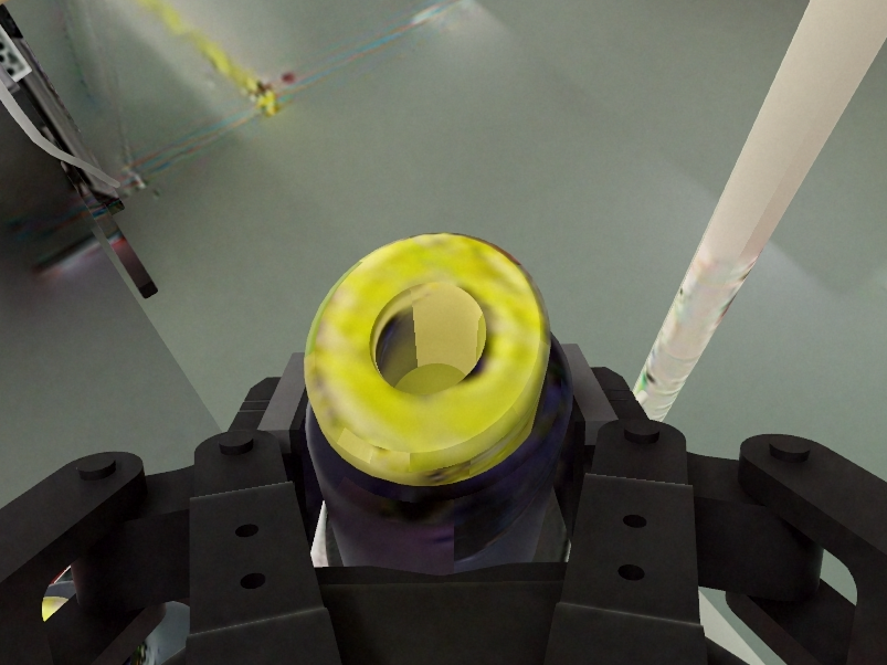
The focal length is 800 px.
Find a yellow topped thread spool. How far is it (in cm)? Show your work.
Location: (449, 345)
Edges: (307, 406), (571, 401)
Size in pixels = √((571 − 307)² + (406 − 401)²) = 264 px
Real size ≈ 3.8 cm
Distance from the camera = focal length × real size ÷ size in pixels = 800 × 3.8 ÷ 264 = 11.5 cm
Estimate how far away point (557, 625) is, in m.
0.066
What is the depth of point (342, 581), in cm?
8.8
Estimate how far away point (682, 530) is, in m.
0.082
